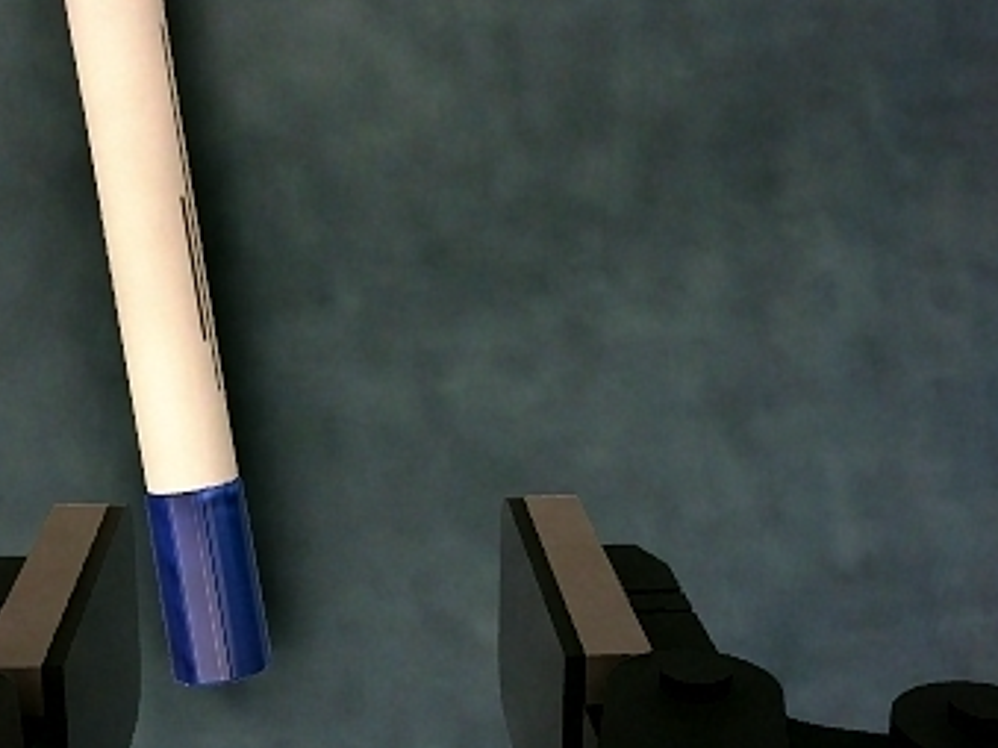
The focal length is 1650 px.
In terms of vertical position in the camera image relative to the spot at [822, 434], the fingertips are further down.
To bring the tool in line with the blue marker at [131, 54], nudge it left.
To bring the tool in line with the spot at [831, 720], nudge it right.
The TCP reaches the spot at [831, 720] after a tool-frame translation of 0.084 metres right, 0.066 metres down and 0.102 metres forward.
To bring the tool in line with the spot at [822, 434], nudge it right.
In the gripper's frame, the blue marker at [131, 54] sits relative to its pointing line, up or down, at 0.042 metres up.
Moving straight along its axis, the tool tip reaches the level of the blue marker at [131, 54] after 0.108 metres.
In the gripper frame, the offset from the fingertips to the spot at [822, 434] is 0.081 metres right, 0.019 metres down and 0.111 metres forward.
